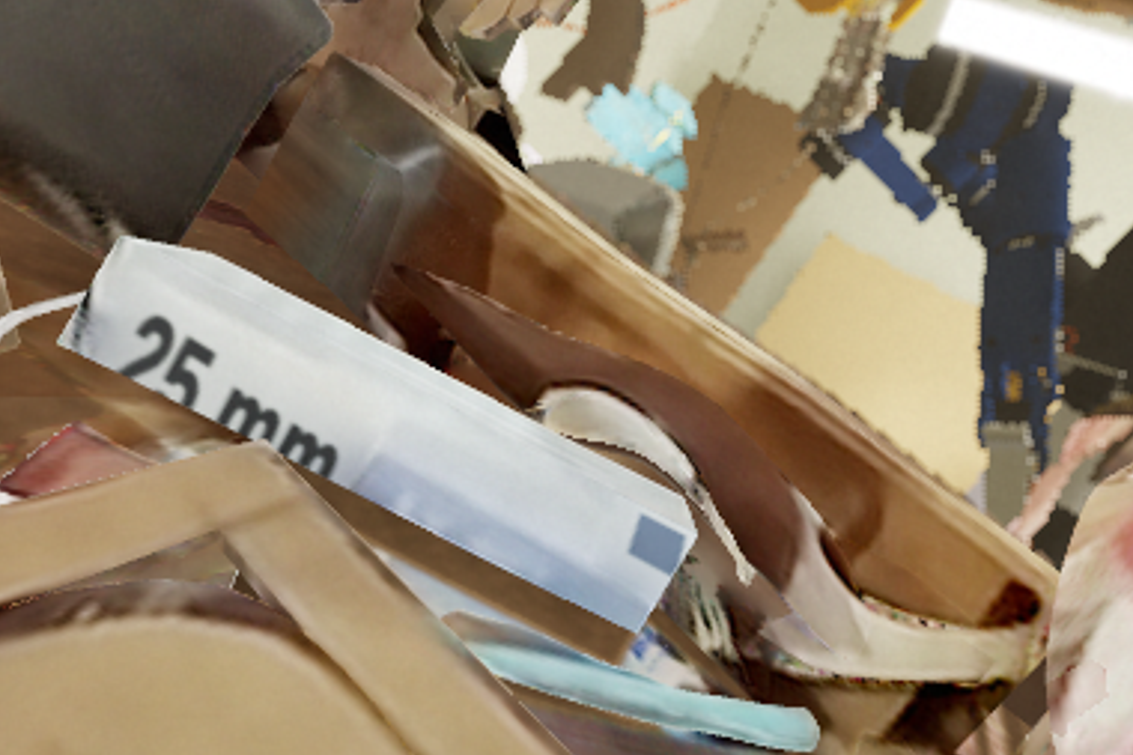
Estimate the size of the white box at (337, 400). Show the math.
Physical size: about 12.2 cm
Edges: (95, 278), (676, 572)
Size in the image = sqrt((676 - 95)^2 + (572 - 278)^2) = 651 px
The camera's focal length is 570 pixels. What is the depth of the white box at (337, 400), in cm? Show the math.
Distance from the camera = focal length * physical size / size in the image = 570 * 12.2 / 651 = 10.7 cm
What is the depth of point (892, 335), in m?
0.173
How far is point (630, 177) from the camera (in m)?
0.216
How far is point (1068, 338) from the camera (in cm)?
15.3
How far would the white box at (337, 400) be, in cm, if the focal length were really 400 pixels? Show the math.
Distance from the camera = focal length * physical size / size in the image = 400 * 12.2 / 651 = 7.5 cm
